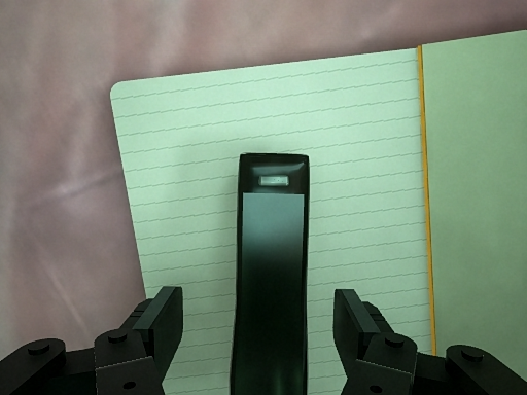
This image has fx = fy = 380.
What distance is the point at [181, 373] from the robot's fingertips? 2.7 inches.
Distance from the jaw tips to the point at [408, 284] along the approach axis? 1.2 inches ahead.
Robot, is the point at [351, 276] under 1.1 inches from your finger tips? no
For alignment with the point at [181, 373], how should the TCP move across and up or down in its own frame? Move 1.5 inches left and 1.9 inches down.
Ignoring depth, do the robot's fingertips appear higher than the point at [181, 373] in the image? Yes.
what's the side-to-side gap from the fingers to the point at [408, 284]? 2.8 inches right.
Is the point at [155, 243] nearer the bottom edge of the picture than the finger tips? No.
